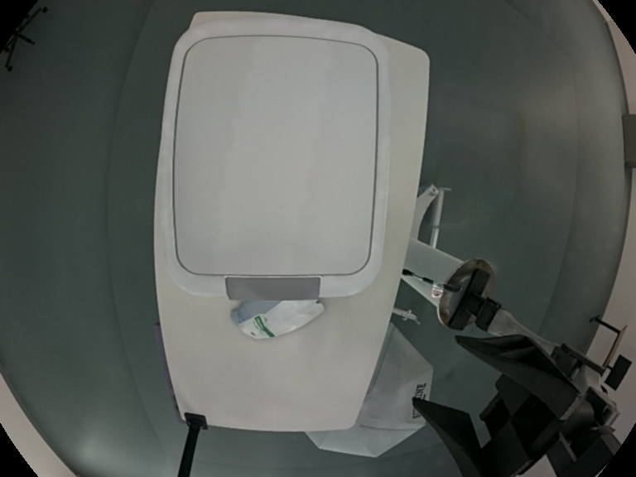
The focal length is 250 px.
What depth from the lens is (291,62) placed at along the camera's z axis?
0.159 m

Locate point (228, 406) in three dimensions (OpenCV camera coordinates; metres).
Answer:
(-0.276, 0.515, 0.626)

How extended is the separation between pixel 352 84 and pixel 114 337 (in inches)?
78.20

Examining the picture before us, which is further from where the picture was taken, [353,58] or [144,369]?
[144,369]

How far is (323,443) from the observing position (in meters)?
1.136

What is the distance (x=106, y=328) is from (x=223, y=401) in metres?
1.344

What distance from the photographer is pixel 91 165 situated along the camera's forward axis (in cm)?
102.9

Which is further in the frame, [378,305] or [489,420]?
[378,305]

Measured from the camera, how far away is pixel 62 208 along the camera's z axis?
103.3cm

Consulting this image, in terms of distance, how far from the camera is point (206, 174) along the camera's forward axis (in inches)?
6.65

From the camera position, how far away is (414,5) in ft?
3.560

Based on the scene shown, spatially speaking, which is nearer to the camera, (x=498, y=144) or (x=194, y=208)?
(x=194, y=208)

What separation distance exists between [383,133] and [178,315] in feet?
1.977

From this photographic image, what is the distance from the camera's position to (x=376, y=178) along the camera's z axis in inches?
7.46

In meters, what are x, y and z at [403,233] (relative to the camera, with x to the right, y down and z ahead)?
(0.205, -0.011, 0.583)

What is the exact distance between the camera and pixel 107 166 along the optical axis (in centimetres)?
105.5

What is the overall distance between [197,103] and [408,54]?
0.580m
